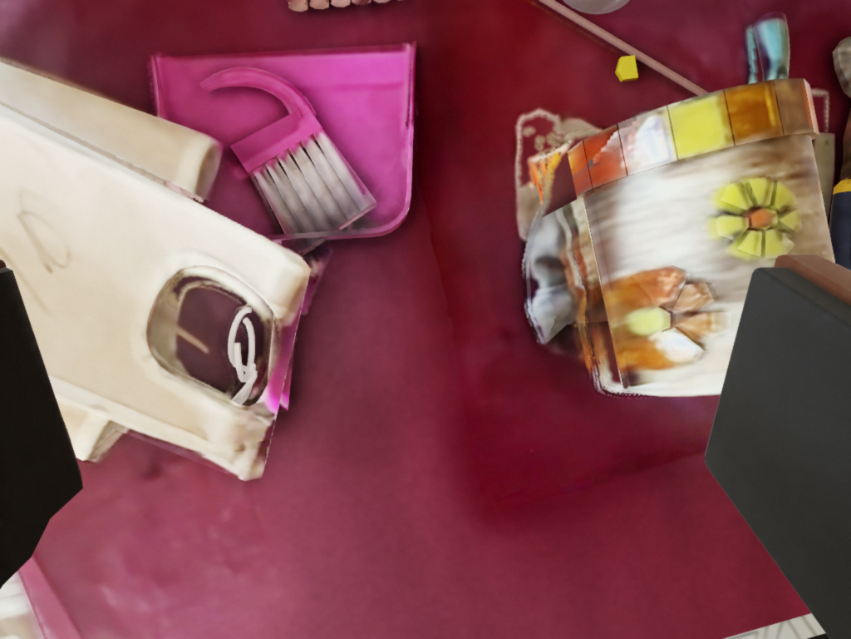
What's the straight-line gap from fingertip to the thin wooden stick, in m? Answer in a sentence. The gap from the gripper tips to the thin wooden stick is around 0.345 m.
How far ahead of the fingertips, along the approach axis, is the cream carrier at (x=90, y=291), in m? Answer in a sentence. Moving straight along its axis, the tool tip reaches the level of the cream carrier at (x=90, y=291) after 0.221 m.
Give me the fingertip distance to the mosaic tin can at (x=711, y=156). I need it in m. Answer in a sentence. The distance from the fingertips to the mosaic tin can is 0.235 m.
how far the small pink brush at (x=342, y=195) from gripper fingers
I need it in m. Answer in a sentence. Distance from the claw tips to the small pink brush at (x=342, y=195) is estimated at 0.276 m.
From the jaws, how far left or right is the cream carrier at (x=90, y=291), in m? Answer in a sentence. The lateral shift required before the jaws line up with the cream carrier at (x=90, y=291) is 0.152 m to the left.
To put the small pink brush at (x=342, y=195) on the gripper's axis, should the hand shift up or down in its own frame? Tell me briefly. Move down.
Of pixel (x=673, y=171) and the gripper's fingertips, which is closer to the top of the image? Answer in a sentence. Pixel (x=673, y=171) is closer to the top edge than the gripper's fingertips.
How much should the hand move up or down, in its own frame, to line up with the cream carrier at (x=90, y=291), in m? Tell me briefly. Move the gripper 0.080 m down.
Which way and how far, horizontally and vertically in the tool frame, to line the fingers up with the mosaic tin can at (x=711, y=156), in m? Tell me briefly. You'd move 0.131 m to the right and 0.013 m down.
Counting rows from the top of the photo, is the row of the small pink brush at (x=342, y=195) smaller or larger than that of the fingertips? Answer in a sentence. The row number is smaller for the small pink brush at (x=342, y=195).
